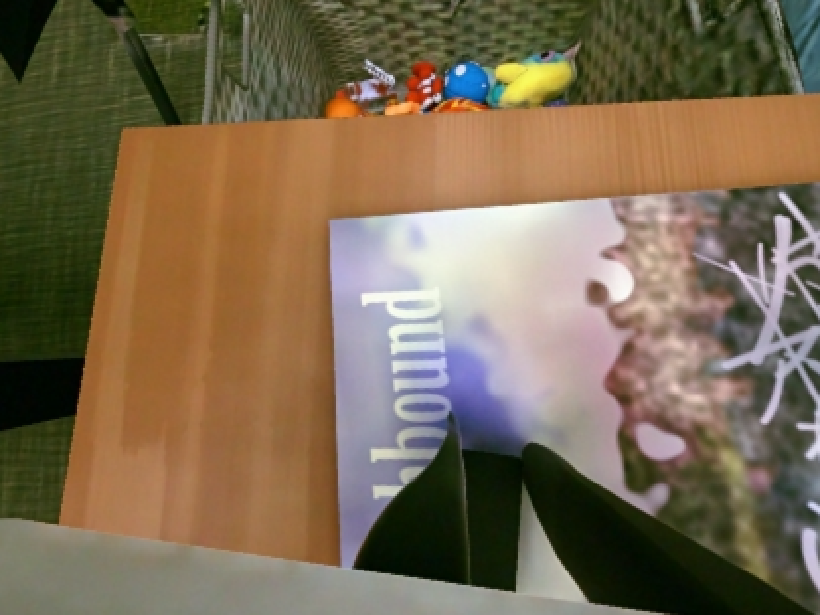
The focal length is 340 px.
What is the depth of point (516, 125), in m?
0.174
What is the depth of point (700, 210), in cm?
15.3
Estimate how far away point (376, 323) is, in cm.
16.2
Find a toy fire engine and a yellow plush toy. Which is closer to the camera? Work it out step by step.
Toy fire engine: at (364, 95), depth ≈ 64.5 cm
Yellow plush toy: at (556, 68), depth ≈ 58.5 cm
Depths: 58.5 < 64.5
Closer: yellow plush toy
